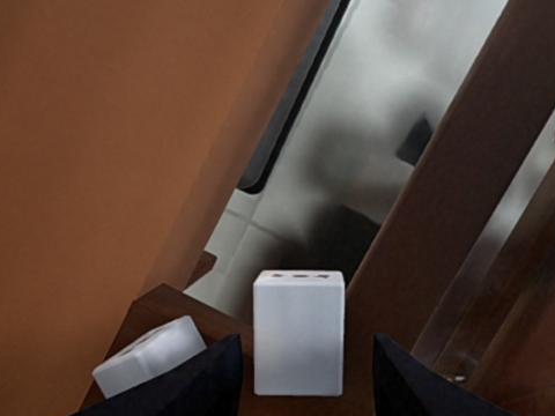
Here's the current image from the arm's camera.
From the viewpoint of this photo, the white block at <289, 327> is 11.5 cm away.
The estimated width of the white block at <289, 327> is 2.4 cm.
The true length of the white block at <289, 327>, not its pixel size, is 3.5 cm.
